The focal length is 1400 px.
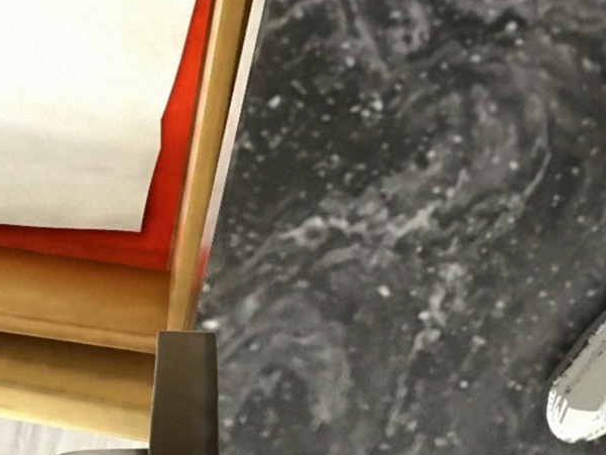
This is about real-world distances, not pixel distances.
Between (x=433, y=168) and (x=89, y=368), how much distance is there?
0.166 meters

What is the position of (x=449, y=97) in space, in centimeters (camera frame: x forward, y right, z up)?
(32.8, 3.4, 3.0)

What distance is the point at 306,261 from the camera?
341 mm

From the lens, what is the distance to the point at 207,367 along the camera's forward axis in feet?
0.494

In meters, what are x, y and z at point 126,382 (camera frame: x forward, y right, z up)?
(0.449, -0.057, -0.050)

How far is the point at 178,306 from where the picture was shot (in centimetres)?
44.0

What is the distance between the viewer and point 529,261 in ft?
1.130

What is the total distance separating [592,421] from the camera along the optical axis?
349 mm

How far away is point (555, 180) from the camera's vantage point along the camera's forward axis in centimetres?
33.7

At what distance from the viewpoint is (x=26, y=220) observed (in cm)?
47.2

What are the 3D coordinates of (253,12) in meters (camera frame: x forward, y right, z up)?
(0.345, -0.012, 0.053)

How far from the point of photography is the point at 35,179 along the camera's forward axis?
47.1cm

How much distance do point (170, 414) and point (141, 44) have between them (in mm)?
331

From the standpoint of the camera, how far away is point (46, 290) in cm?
46.0
